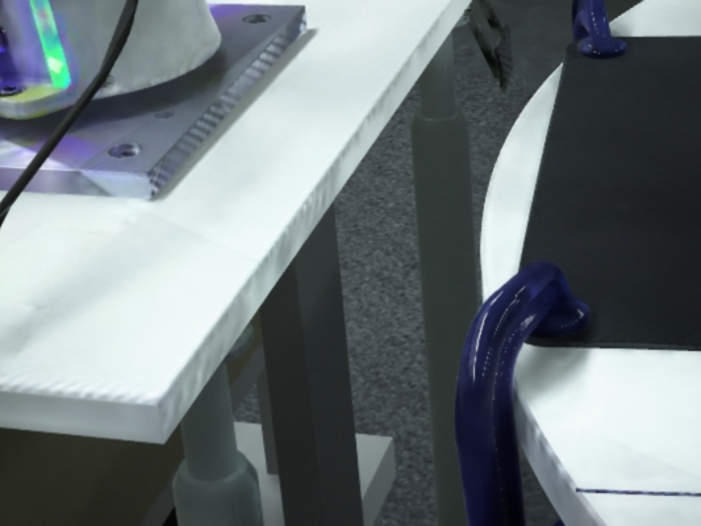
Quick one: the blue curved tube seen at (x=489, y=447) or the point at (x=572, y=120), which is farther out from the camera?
The point at (x=572, y=120).
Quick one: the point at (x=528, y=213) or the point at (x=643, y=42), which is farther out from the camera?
The point at (x=643, y=42).
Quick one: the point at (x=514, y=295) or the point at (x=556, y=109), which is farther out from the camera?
The point at (x=556, y=109).
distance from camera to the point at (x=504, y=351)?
0.701 metres.
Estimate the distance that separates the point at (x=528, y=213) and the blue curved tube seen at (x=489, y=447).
0.189 metres.
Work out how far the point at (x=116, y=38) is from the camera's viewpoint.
0.797 metres.
